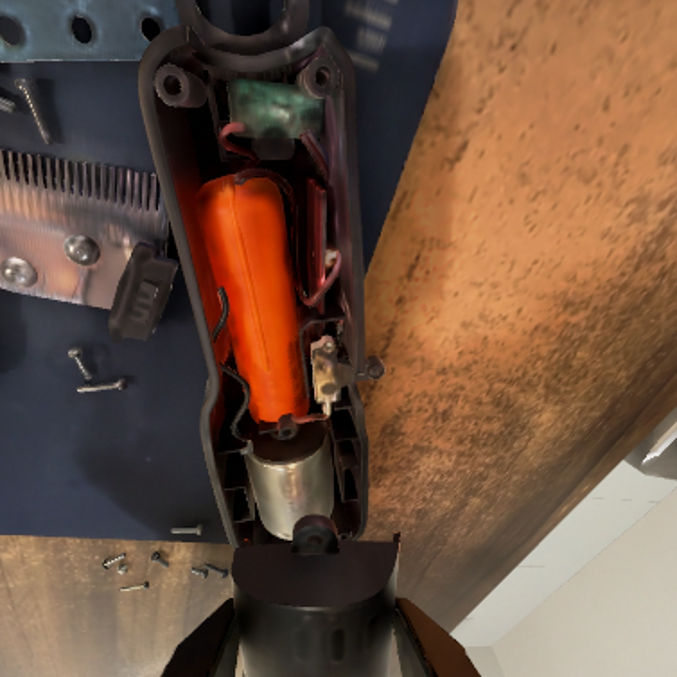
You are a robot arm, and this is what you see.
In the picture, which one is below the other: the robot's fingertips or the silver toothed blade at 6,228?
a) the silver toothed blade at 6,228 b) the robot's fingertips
b) the robot's fingertips
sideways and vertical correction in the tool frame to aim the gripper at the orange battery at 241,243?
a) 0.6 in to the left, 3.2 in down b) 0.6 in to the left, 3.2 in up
b) 0.6 in to the left, 3.2 in up
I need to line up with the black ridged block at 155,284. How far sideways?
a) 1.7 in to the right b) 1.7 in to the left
b) 1.7 in to the left
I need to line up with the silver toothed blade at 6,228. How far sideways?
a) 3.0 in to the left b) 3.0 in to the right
a) 3.0 in to the left
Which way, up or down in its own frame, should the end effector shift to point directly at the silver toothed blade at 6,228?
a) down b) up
b) up
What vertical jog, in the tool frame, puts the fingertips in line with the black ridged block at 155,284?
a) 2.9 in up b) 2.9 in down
a) 2.9 in up
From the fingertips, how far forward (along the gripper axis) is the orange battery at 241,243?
0.3 in
